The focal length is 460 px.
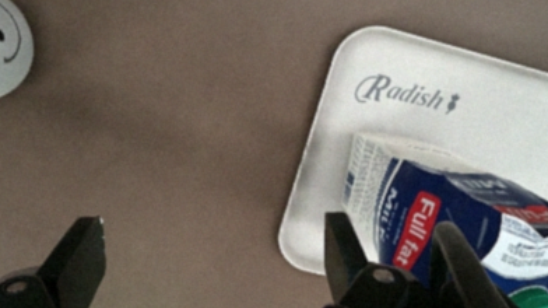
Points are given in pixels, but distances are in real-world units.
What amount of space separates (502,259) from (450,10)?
238 mm

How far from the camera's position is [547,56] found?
0.392m

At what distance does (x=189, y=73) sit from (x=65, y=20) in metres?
0.107

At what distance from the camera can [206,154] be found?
1.301 feet

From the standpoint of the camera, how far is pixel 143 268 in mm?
425

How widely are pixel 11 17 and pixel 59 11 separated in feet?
0.130

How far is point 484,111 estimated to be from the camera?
0.399m

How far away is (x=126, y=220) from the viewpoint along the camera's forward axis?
0.410 meters

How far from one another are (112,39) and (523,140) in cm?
35.8

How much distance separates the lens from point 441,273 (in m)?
0.127

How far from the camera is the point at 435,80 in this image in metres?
0.388

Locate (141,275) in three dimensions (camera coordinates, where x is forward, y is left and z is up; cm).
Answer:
(42.7, 12.5, -11.2)

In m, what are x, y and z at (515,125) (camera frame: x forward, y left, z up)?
(0.405, -0.205, 0.025)

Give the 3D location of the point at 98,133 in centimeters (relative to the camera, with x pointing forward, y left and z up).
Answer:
(38.4, 15.1, 1.8)

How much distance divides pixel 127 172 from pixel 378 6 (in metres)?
0.252

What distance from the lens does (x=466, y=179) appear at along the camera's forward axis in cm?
28.2

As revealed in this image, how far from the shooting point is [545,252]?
0.677 feet

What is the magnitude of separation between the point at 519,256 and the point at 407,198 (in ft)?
0.240
